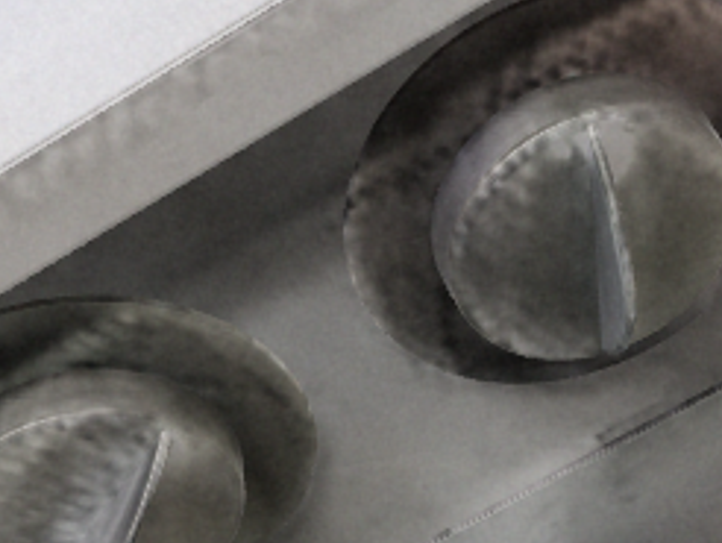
- Depth of the stove knob @ (63, 515) from the viewer (inches)? A rough figure will do. Use a full sentence.
- The depth of the stove knob @ (63, 515) is 6 inches.
- Guess how far the point at (306, 127) is from the lens. I need it in inches. A rough figure will do. Use a full sentence.
- The point at (306, 127) sits 5 inches from the camera.
- What's the depth of the point at (224, 48) in this frame (inches)? A rough figure will do. Use a full sentence.
- The estimated depth of the point at (224, 48) from the camera is 5 inches.
- Could you tell me how far apart the point at (465, 27) and the stove knob @ (63, 515) really are (inches)? A rough figure will do. Use a full sentence.
- The estimated distance from the stove knob @ (63, 515) to the point at (465, 27) is 3 inches.
- Could you estimate how far the point at (465, 27) is from the camera (inches)? A rough figure will do. Use a full sentence.
- As far as I can tell, the point at (465, 27) is 5 inches from the camera.
